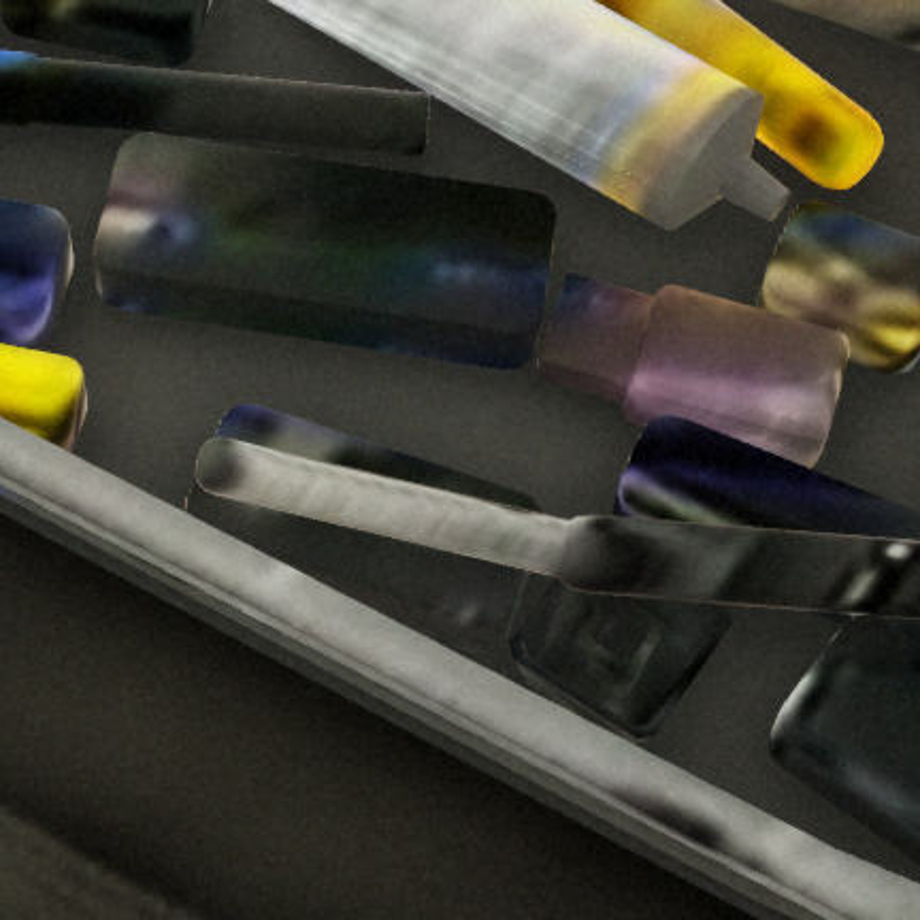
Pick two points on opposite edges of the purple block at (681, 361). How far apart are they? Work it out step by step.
Actual size ≈ 3.2 cm
Edge pixels: (549, 326), (836, 402)
Size in the image = √((836 − 549)² + (402 − 326)²) = 297 px
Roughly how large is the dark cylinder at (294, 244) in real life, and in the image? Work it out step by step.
Actual size ≈ 5.0 cm
Edge pixels: (102, 215), (546, 284)
Size in the image = √((546 − 102)² + (284 − 215)²) = 449 px
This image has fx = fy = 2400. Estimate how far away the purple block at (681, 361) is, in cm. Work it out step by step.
Distance = focal length × actual size ÷ size in the image = 2400 × 3.2 ÷ 297 = 25.9 cm
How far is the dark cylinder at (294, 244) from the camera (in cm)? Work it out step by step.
Distance = focal length × actual size ÷ size in the image = 2400 × 5.0 ÷ 449 = 26.7 cm
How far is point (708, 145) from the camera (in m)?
0.26
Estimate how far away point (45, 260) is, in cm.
26.3
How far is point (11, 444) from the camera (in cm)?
23.2
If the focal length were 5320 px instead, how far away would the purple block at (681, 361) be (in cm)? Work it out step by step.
Distance = focal length × actual size ÷ size in the image = 5320 × 3.2 ÷ 297 = 57.3 cm
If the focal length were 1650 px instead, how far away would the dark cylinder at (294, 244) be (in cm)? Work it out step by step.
Distance = focal length × actual size ÷ size in the image = 1650 × 5.0 ÷ 449 = 18.4 cm
